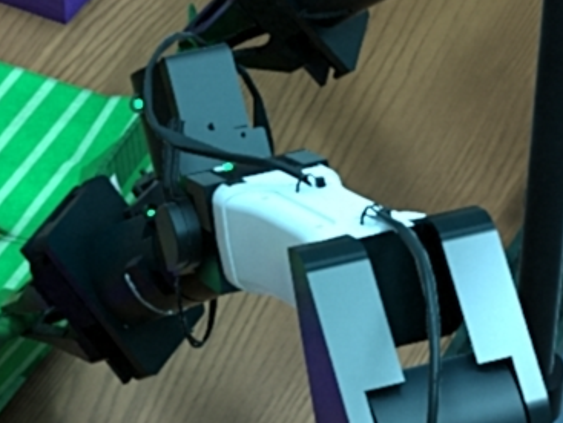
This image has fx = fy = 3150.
> Estimate depth: the spot at pixel <316, 200>.
1.51 metres
> Tell me the distance between the camera and the spot at pixel <106, 313>.
1.73 metres
> what is distance of the spot at pixel <332, 362> to the camera
1.37 metres
> If you measured from the camera, would the spot at pixel <554, 83> or the spot at pixel <344, 236> be closer?
the spot at pixel <344, 236>
> Estimate how far from the lens the spot at pixel <183, 298> is.
1.70 metres
> Say the depth of the spot at pixel <537, 97>.
1.72 metres
